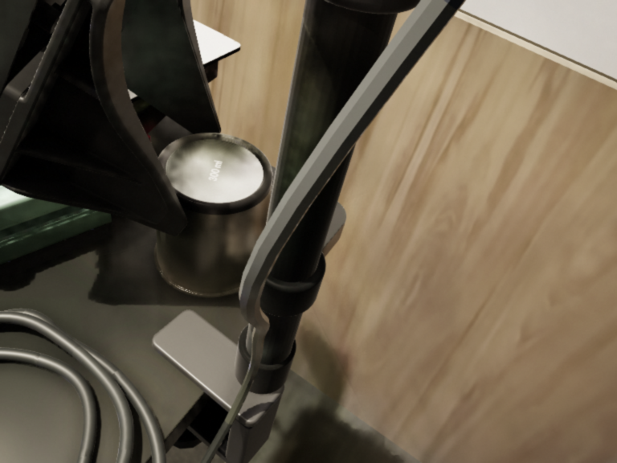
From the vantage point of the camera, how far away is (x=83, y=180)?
0.755 ft

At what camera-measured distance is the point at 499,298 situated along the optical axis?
78.5cm

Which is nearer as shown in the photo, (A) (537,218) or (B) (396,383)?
(A) (537,218)

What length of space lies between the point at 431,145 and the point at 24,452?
1.940 ft

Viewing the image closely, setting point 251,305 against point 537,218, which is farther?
point 537,218

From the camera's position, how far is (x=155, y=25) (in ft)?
0.87

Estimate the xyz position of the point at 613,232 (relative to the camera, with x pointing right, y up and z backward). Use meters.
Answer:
(0.363, -0.001, -0.632)

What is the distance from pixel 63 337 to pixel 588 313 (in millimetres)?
676

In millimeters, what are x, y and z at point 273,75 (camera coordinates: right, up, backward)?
(-52, 230, -786)

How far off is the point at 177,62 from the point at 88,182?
0.283 feet

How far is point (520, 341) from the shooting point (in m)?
0.81

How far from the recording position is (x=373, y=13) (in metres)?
0.11

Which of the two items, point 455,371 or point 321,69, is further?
point 455,371

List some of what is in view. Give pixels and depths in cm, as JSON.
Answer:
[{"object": "cable coil", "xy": [27, 318], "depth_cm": 26.0}]

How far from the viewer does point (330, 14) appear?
118 mm

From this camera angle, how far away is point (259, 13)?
738 mm

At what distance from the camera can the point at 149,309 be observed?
0.951 feet

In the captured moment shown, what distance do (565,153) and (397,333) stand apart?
0.47 meters
